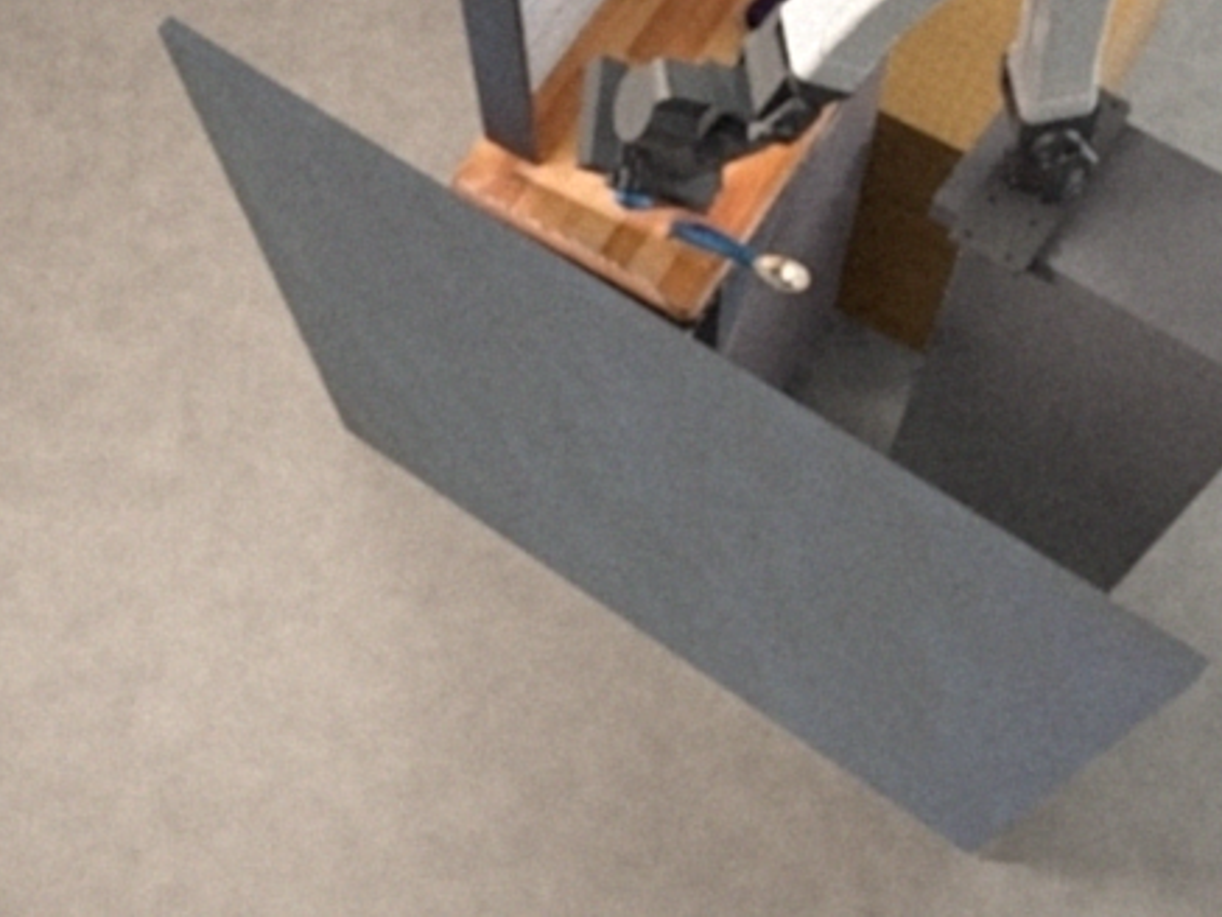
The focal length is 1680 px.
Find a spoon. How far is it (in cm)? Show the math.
Pixel: (731, 247)
Opposite edges: (671, 221), (806, 284)
Size in pixels = sqrt((806 - 671)^2 + (284 - 221)^2) = 149 px
Real size ≈ 13.2 cm
Distance from the camera = focal length * real size / size in pixels = 1680 * 13.2 / 149 = 148.8 cm
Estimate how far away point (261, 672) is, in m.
2.134
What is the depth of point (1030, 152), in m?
1.342
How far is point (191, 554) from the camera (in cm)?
220.0
